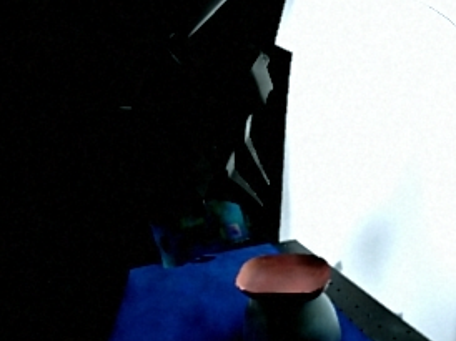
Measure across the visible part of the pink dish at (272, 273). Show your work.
Physical size ≈ 13.5 cm
Edge pixels: (236, 277), (329, 277)
Apparent size = 329 − 236 = 93 px
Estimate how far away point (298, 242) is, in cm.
87.0
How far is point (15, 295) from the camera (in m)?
0.778
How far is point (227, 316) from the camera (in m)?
0.551
